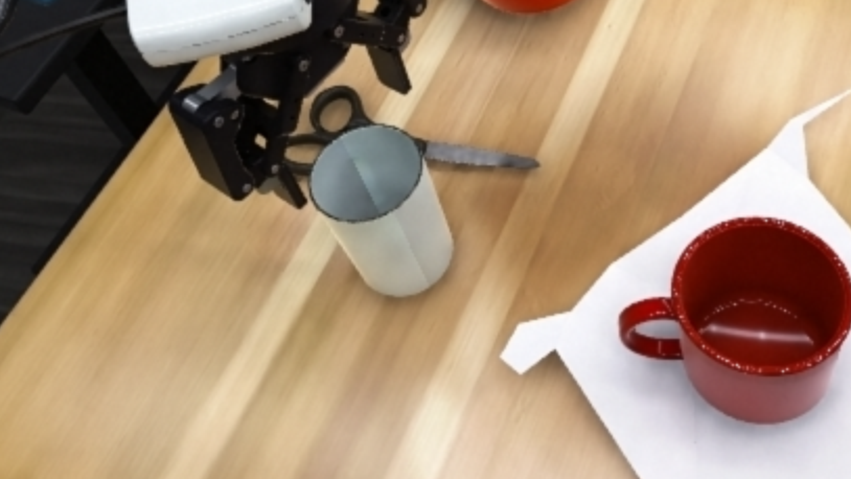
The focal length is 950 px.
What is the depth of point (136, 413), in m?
0.604
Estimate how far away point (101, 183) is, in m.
1.894
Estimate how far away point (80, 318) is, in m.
0.659
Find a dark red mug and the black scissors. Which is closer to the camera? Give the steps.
Dark red mug: at (789, 312), depth ≈ 54.6 cm
Black scissors: at (297, 139), depth ≈ 70.5 cm
Depths: 54.6 < 70.5
Closer to the camera: dark red mug
